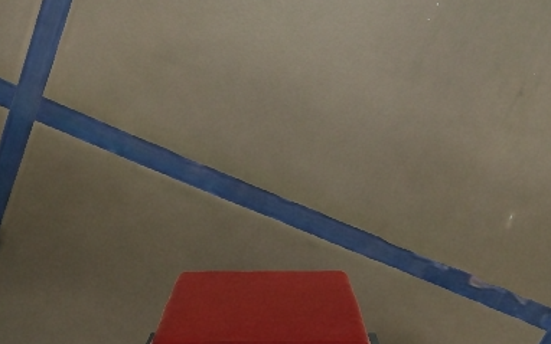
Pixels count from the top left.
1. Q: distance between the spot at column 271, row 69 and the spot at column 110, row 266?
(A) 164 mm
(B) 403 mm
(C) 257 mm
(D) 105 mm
D
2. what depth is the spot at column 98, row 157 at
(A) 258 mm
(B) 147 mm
A
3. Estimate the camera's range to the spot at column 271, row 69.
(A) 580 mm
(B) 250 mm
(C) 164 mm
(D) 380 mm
B
